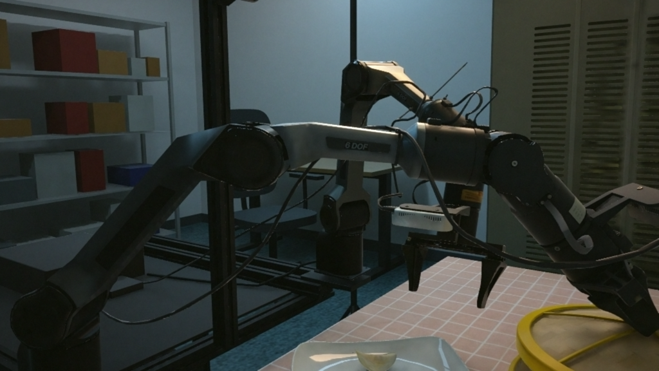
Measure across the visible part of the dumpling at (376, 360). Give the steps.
Real span ~ 5.0 cm
Opposite edges: (358, 360), (394, 361)
Span in pixels = sqrt((394 - 358)**2 + (361 - 360)**2) = 36 px
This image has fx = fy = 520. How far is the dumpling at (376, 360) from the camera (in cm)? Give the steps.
Depth = focal length * real span / span in pixels = 520 * 5.0 / 36 = 72.2 cm
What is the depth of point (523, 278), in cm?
113.8
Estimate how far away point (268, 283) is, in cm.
116.1
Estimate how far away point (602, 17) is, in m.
1.274
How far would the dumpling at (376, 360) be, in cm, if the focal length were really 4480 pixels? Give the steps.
Depth = focal length * real span / span in pixels = 4480 * 5.0 / 36 = 622.2 cm
